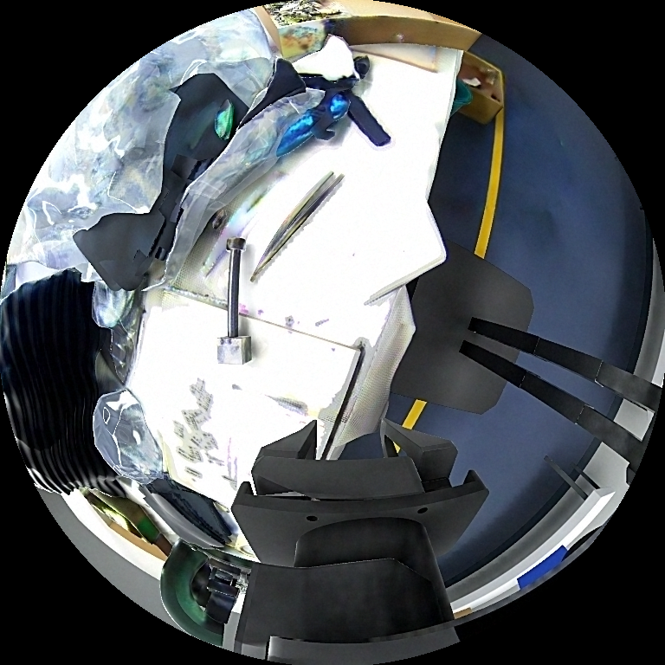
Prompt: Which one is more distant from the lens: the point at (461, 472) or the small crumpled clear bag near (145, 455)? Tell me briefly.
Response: Farther: the point at (461, 472)

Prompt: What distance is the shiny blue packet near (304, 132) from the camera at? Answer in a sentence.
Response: It's about 17.2cm away.

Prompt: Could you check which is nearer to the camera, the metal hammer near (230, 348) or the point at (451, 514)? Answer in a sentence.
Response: The point at (451, 514) is in front.

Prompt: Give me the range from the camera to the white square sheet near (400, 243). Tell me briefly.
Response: About 21.1cm from the camera.

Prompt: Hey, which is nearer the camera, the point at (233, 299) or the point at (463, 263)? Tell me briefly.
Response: The point at (233, 299), by the look of it.

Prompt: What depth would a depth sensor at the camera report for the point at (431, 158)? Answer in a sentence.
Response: The depth is 19.1cm.

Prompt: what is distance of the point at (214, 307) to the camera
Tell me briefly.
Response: Close to 21.7cm.

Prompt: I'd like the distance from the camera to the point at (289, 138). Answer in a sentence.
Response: The point at (289, 138) sits about 17.3cm away.

